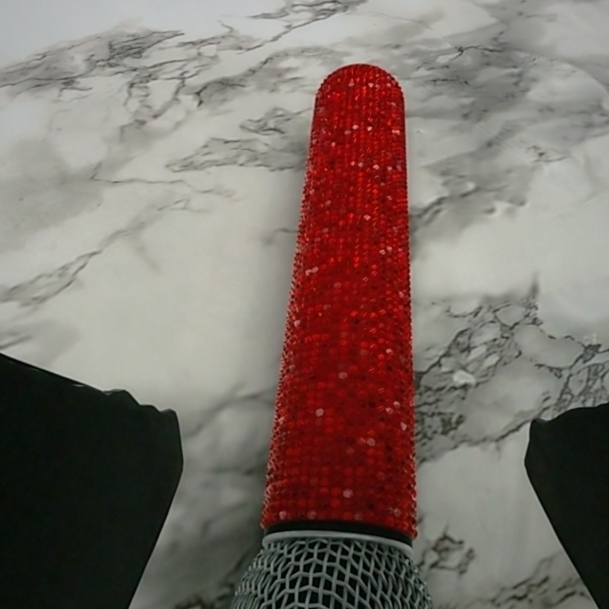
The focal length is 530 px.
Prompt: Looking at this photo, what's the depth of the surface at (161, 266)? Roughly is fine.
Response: Roughly 21 cm.

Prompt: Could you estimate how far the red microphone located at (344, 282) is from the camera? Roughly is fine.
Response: Roughly 16 cm.

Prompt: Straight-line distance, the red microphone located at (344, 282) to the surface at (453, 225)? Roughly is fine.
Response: Roughly 9 cm.

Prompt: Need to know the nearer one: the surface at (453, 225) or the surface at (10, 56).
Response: The surface at (453, 225).

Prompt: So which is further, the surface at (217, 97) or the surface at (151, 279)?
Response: The surface at (217, 97).

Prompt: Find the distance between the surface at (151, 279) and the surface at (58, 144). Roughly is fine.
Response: Roughly 9 cm.

